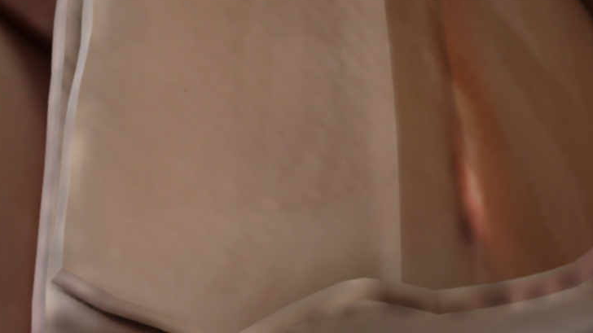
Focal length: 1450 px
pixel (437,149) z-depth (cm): 27.3
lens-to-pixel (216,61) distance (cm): 24.0
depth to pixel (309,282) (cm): 22.1
